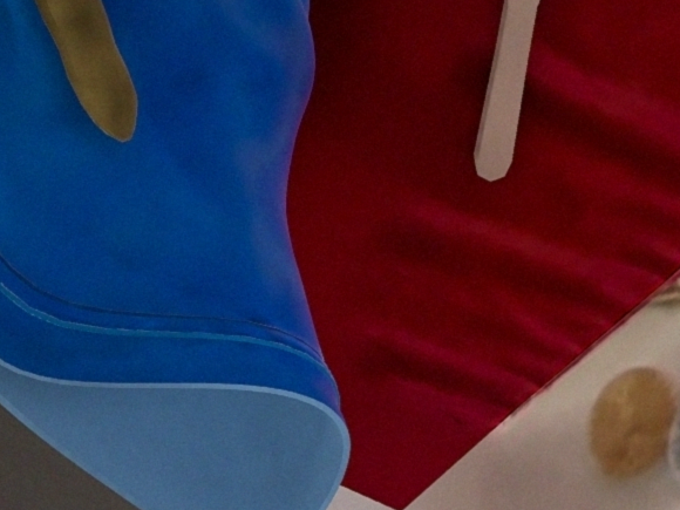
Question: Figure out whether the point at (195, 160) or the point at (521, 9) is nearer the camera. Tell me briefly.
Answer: The point at (195, 160) is nearer the lens.

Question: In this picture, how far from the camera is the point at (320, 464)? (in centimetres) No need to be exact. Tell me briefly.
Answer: Estimated at 18 cm.

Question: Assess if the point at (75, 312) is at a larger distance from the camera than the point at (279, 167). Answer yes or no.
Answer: No

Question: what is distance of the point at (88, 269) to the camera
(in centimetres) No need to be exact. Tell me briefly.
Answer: Estimated at 17 cm.

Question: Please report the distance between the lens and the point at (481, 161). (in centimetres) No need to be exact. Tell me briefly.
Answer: About 41 cm from the camera.

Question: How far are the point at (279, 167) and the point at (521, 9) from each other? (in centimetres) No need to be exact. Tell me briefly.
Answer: Straight line: 17 cm.

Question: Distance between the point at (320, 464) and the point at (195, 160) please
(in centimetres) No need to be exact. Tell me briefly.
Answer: Roughly 8 cm in a straight line.

